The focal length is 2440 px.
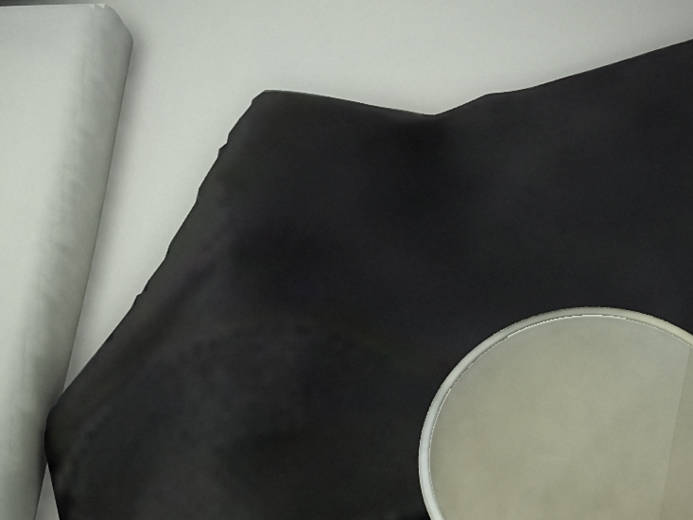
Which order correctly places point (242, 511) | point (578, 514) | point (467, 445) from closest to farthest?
point (467, 445)
point (578, 514)
point (242, 511)

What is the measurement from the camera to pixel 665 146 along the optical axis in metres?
0.844

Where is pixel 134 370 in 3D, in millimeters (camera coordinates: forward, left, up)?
(826, 72, -37)

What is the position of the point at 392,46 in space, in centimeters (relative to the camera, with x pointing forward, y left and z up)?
(89.7, -1.7, 7.8)

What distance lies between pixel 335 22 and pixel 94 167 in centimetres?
10.8

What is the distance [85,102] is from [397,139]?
0.368 ft

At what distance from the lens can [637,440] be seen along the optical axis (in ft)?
2.338

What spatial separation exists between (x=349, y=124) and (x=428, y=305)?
0.077 metres

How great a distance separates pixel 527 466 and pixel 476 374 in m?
0.052

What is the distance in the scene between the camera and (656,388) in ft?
2.268

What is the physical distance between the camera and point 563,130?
86.0cm

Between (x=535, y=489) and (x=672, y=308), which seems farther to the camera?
(x=672, y=308)

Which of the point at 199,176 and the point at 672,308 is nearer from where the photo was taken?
the point at 672,308

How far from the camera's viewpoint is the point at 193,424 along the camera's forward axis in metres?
0.816

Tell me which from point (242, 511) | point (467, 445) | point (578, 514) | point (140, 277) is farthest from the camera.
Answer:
point (140, 277)

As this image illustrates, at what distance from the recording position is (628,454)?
0.720m

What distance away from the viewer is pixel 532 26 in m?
0.895

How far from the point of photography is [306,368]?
2.678 ft

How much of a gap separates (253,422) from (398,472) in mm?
53

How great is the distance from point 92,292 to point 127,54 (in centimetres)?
9.8

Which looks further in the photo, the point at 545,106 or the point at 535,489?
the point at 545,106

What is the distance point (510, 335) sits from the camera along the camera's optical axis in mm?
680

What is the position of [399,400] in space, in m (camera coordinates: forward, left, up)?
(0.807, -0.017, -0.046)
